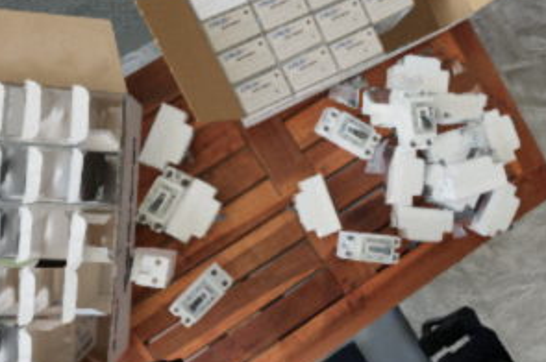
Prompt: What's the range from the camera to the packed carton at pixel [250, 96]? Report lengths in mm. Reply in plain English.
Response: About 549 mm from the camera.

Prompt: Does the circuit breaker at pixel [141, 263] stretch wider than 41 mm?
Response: Yes.

